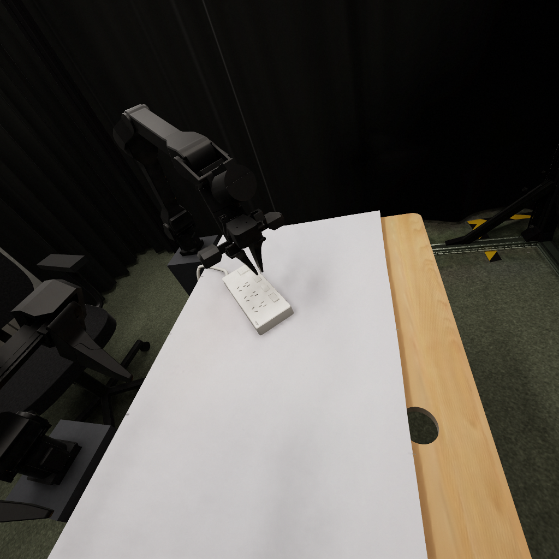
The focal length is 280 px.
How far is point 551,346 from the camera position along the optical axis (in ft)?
3.307

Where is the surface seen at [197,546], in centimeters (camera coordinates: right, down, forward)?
(-10.5, 34.5, 35.6)

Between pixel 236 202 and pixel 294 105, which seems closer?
pixel 236 202

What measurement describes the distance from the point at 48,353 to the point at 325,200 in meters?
1.599

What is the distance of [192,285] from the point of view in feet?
3.137

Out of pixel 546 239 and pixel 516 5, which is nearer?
pixel 516 5

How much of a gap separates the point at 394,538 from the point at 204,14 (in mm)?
1898

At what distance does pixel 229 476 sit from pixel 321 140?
1.590 metres

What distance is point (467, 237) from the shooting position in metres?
1.407

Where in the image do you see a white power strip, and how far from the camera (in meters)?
[259,295], 0.630 meters

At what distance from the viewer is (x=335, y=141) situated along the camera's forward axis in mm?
1566

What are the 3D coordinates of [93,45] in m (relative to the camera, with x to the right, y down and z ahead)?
(-0.970, -1.224, 1.440)

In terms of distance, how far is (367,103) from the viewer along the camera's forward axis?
1.427m

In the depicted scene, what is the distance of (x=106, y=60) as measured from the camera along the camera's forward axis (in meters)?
1.486

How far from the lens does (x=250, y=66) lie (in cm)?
137.7

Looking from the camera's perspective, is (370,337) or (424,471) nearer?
(424,471)

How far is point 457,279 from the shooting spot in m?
1.335

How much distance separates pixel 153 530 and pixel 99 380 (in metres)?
1.436
